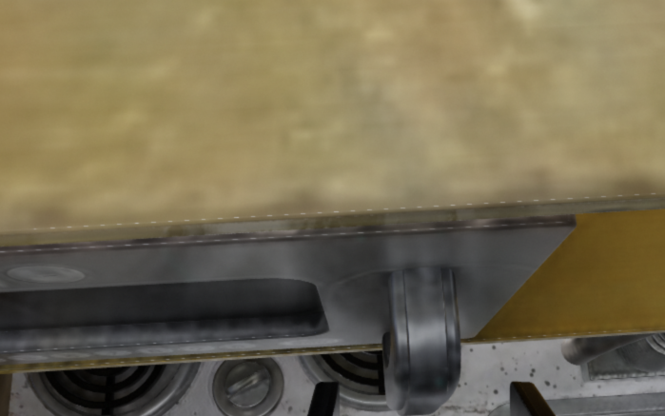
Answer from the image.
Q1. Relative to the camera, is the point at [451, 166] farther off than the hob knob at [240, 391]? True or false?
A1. false

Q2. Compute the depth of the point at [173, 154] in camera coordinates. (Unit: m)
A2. Looking through the camera, the point at [173, 154] is about 0.140 m away.

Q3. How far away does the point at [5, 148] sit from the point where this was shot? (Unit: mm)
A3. Looking through the camera, the point at [5, 148] is about 142 mm away.

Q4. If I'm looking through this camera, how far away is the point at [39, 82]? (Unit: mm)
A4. Measured from the camera, the point at [39, 82] is 147 mm away.

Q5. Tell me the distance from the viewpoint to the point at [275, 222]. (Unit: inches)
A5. From where the picture was taken, the point at [275, 222] is about 5.4 in away.

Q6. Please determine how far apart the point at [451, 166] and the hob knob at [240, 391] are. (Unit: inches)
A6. The hob knob at [240, 391] lies at a distance from the point at [451, 166] of about 16.4 in.

